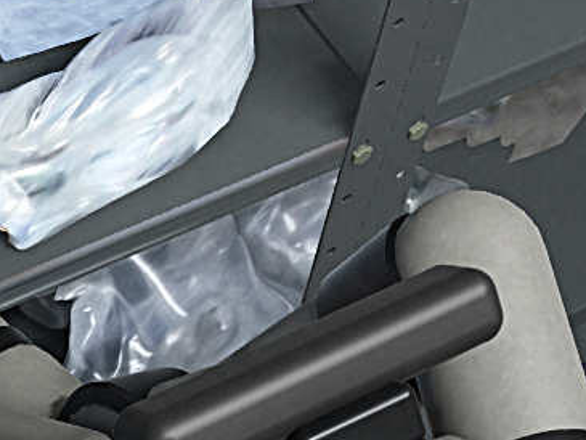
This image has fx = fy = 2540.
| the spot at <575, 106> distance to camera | 2.08 metres |
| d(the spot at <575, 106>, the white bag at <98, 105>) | 0.72 metres |
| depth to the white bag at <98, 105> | 1.45 metres |
